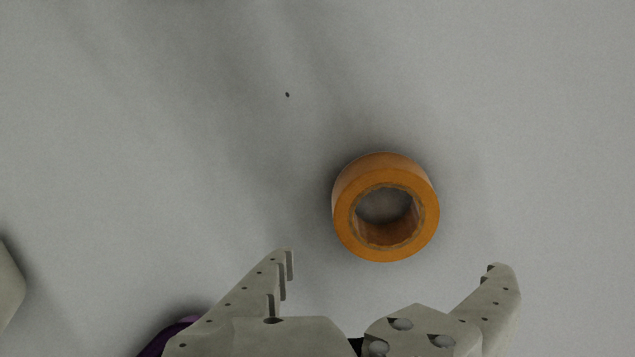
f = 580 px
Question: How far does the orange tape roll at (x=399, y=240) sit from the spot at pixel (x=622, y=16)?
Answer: Approx. 117 mm.

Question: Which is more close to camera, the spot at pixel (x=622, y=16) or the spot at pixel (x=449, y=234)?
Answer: The spot at pixel (x=622, y=16).

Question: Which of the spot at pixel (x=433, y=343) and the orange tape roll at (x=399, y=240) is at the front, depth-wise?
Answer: The spot at pixel (x=433, y=343).

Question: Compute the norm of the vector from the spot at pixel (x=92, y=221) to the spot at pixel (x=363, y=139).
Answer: Approx. 119 mm.

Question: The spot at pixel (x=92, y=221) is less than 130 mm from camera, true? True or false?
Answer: False.

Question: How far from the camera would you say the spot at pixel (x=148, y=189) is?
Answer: Approx. 238 mm.

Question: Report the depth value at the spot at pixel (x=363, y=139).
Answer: Approx. 230 mm.

